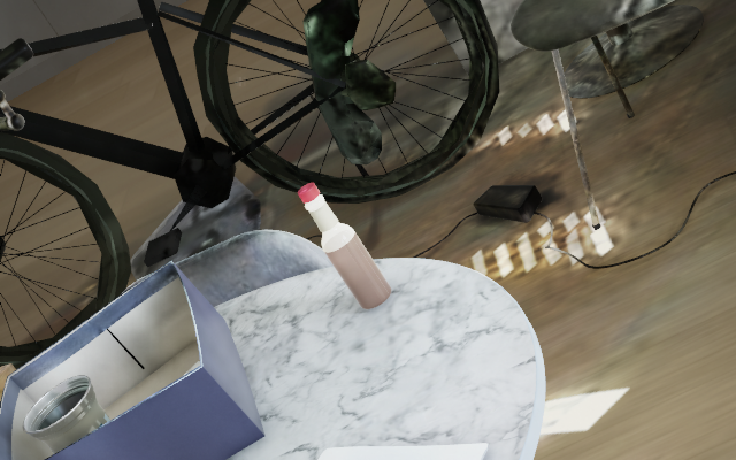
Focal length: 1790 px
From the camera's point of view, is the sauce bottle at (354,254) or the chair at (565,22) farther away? the chair
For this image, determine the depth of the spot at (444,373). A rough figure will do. about 2.0 meters
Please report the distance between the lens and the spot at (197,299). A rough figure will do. about 2.2 meters
